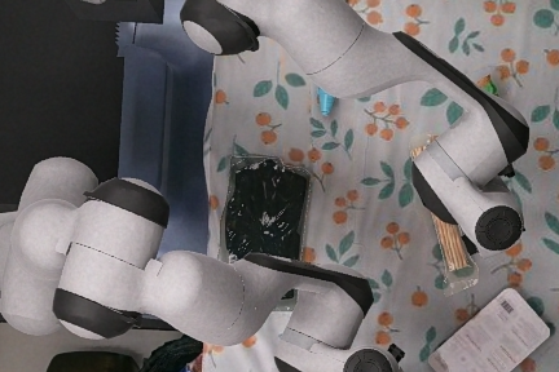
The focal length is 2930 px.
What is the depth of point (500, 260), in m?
4.517
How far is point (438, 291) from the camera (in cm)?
451.4
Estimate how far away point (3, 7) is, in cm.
511.9
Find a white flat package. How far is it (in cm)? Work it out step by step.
Pixel: (474, 364)
Opposite edges: (467, 321), (511, 370)
Size in the image = sqrt((511 - 467)^2 + (370 - 321)^2) = 66 px
Real size: about 10.1 cm
Distance = focal length * real size / size in the image = 2930 * 10.1 / 66 = 448.4 cm
